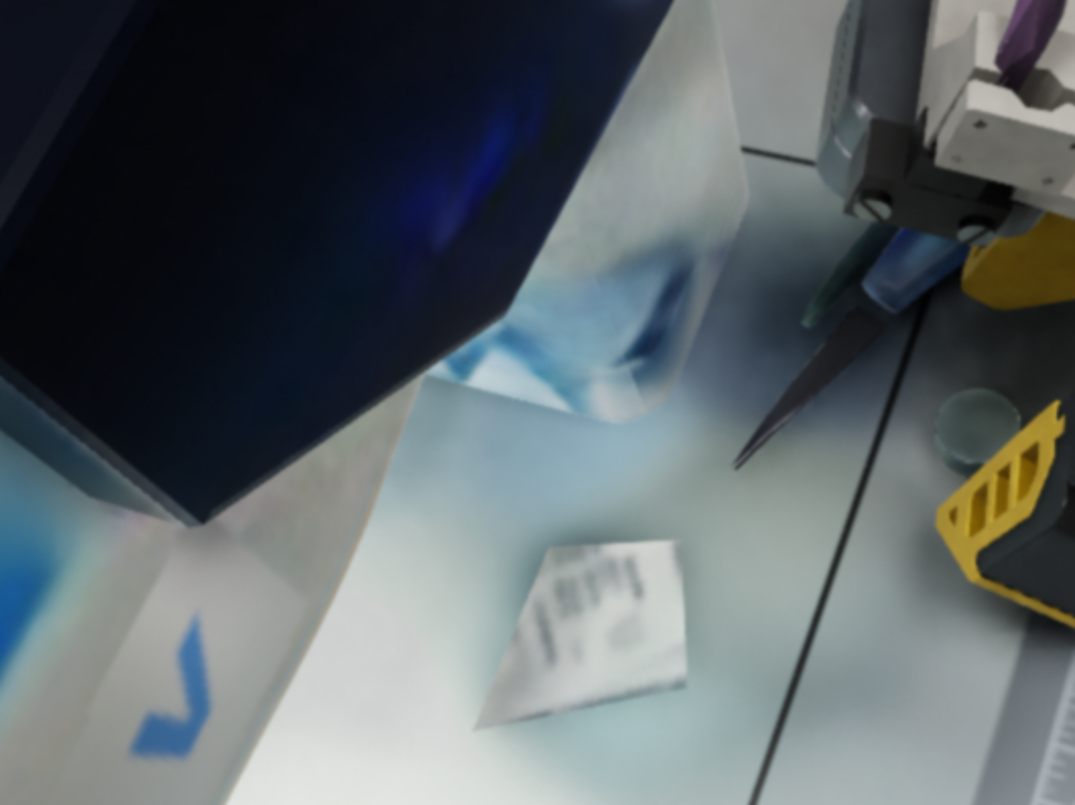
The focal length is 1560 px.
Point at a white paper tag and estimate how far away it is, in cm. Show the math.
Location: (626, 631)
Endpoints: (570, 546), (580, 709)
Size in pixels = √((580 − 570)² + (709 − 546)²) = 163 px
True size ≈ 4.1 cm
Distance = focal length × true size ÷ size in pixels = 1560 × 4.1 ÷ 163 = 39.2 cm
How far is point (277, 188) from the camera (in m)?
0.171
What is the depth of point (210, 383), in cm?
16.8
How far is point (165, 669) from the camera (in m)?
0.204
